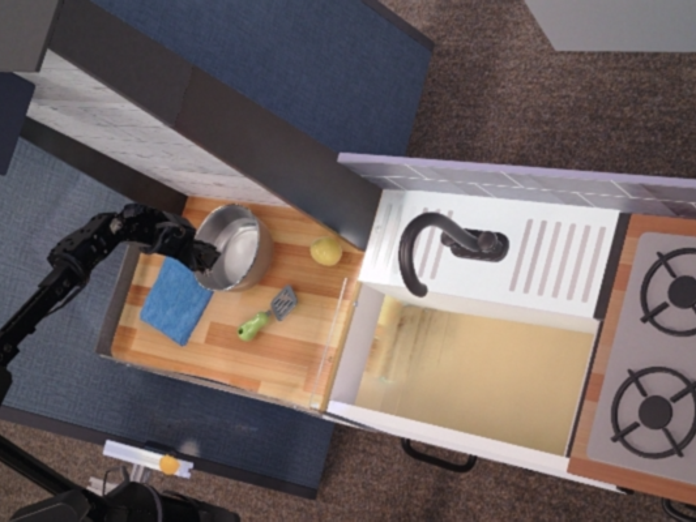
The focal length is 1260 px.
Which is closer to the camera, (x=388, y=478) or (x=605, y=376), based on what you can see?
(x=605, y=376)

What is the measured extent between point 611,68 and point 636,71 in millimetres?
45

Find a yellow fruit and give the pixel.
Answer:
[331,256]

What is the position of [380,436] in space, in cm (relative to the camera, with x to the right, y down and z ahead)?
(5.4, 29.1, 208.8)

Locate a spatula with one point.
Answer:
[280,296]

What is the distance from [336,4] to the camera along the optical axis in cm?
208.2

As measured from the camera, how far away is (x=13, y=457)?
1.351m

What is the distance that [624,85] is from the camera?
2015 mm

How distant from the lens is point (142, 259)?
1.768 meters

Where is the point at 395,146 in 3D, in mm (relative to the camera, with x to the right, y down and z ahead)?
(83, -201, 2217)

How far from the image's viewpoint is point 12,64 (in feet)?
3.800

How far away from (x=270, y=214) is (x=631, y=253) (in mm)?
515

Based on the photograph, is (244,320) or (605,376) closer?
(605,376)

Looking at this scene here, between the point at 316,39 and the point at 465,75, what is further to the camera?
the point at 465,75

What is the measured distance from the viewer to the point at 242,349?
160.6cm

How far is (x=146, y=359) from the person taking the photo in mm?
1702

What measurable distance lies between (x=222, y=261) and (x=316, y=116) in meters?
0.476

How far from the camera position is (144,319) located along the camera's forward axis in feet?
5.641

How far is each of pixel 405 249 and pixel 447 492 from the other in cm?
76.7
